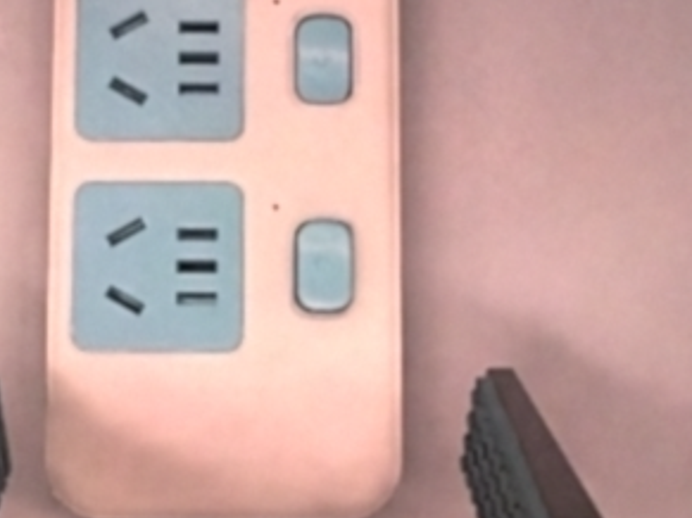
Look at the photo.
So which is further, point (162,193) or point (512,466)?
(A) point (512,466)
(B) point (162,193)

B

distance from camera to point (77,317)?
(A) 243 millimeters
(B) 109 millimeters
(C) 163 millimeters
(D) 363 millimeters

C

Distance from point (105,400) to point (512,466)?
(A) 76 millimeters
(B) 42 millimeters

A

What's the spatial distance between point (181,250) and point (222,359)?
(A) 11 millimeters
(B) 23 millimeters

B

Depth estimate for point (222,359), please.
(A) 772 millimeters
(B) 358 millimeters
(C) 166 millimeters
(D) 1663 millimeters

C

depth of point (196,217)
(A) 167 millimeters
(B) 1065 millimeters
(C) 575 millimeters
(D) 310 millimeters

A

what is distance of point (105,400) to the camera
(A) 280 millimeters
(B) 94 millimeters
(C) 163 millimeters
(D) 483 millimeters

C

